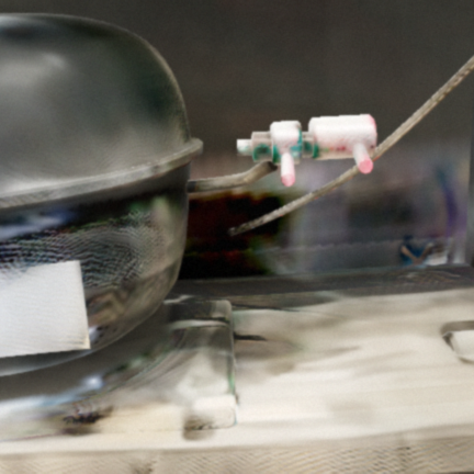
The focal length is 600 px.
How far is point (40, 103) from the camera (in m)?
0.211
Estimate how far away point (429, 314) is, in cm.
34.3
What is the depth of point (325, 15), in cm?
39.1
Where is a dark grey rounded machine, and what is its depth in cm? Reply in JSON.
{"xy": [13, 161], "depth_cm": 20.8}
